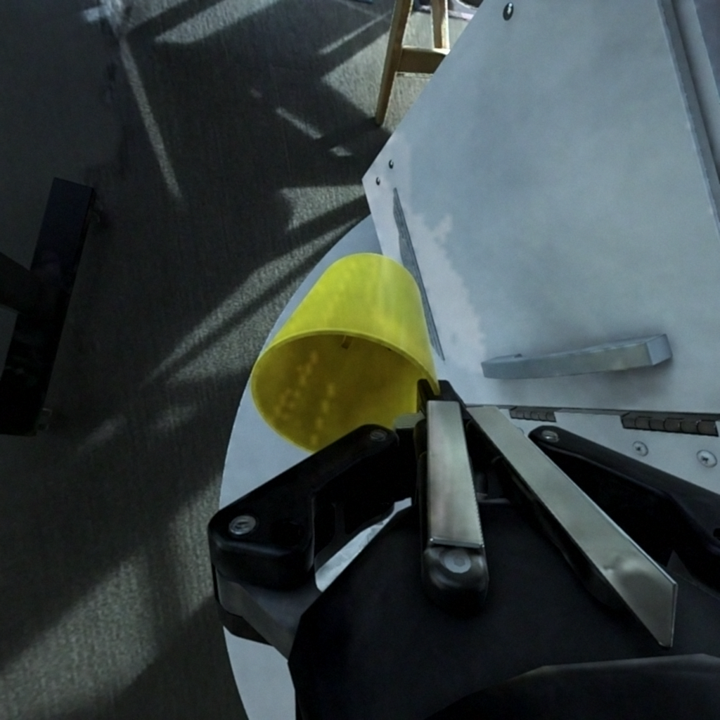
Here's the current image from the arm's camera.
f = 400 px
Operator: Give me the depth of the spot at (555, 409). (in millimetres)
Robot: 286 mm
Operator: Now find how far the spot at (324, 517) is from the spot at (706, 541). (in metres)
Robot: 0.084 m
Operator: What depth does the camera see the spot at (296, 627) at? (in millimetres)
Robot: 73 mm
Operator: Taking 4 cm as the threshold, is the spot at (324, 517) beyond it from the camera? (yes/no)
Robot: yes
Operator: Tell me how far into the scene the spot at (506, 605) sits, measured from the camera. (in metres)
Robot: 0.069 m
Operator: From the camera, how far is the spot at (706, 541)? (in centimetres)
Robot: 8.2 cm
